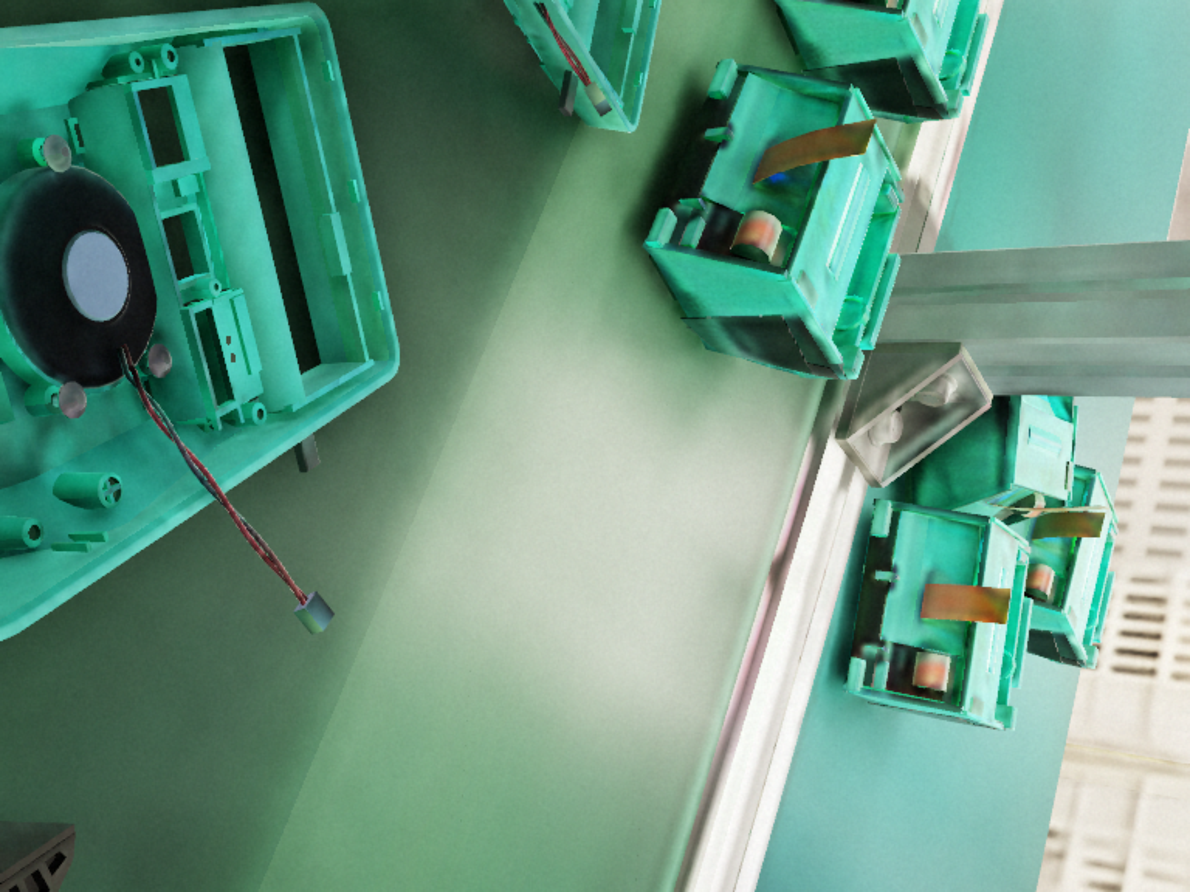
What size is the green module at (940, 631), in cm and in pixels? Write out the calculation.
Actual span ≈ 7.5 cm
Endpoints: (927, 716), (960, 512)
Apparent span = sqrt((960 - 927)^2 + (716 - 512)^2) = 207 px
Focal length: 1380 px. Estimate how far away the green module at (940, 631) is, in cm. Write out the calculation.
Depth = focal length * actual span / apparent span = 1380 * 7.5 / 207 = 50.0 cm
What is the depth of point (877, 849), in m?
0.540
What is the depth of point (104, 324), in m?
0.231
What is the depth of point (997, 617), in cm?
47.9
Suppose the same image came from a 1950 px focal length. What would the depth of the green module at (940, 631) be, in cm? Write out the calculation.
Depth = focal length * actual span / apparent span = 1950 * 7.5 / 207 = 70.7 cm
